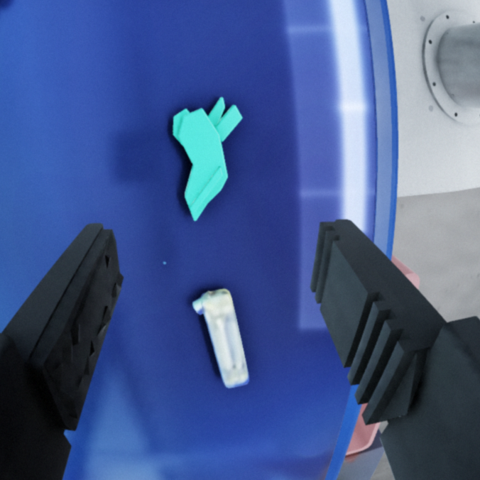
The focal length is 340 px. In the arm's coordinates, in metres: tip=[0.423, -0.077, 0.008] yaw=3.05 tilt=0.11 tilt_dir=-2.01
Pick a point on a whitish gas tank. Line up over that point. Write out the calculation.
Whitish gas tank: at (236, 373)
Where the gripper would land: (206, 185)
Offset right in the picture ≈ 0.014 m
Offset up in the picture ≈ -0.100 m
Picture right, in the arm's axes = (cos(yaw), sin(yaw)) = (cos(3.05), sin(3.05)) = (-0.996, 0.091)
Picture up, in the arm's axes = (-sin(yaw), cos(yaw)) = (-0.091, -0.996)
Move = offset right × picture right + offset up × picture up = 0.014 × (-0.996, 0.091) + (-0.100) × (-0.091, -0.996) = (-0.005, 0.101) m
Goal = tip + move = (0.423, -0.077) + (-0.005, 0.101) = (0.418, 0.024) m
Length of the move = √((-0.005)² + 0.101²) = 0.101 m
Lined up already (within 0.02 m)? 0.101 ≥ 0.02, so no
